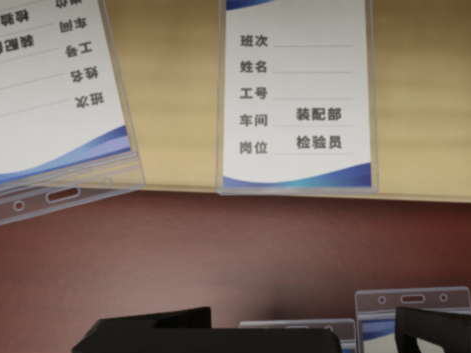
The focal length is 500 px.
so is the spot at pixel (204, 101) left of the tool tip or what
True or false?
=> true
how much further does the gripper need to advance to be level with the spot at pixel (204, 101)
=> Close to 1.2 in.
